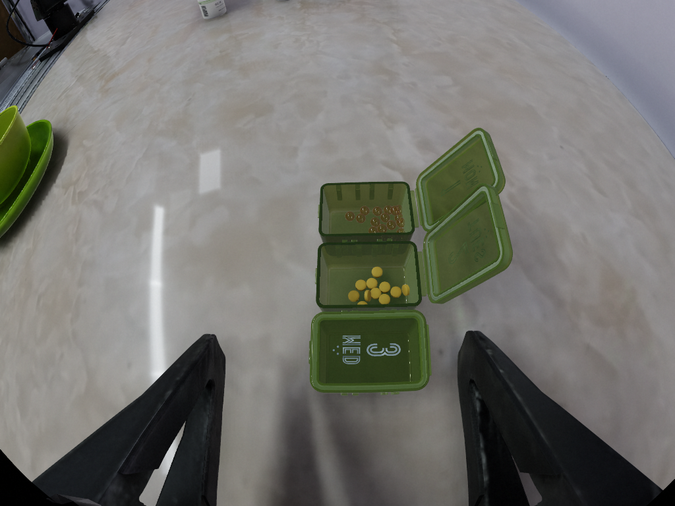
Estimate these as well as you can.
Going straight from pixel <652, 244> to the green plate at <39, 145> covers 52 cm.
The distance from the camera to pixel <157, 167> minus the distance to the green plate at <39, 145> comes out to -4 cm.
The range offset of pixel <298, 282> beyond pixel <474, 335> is 5 cm.
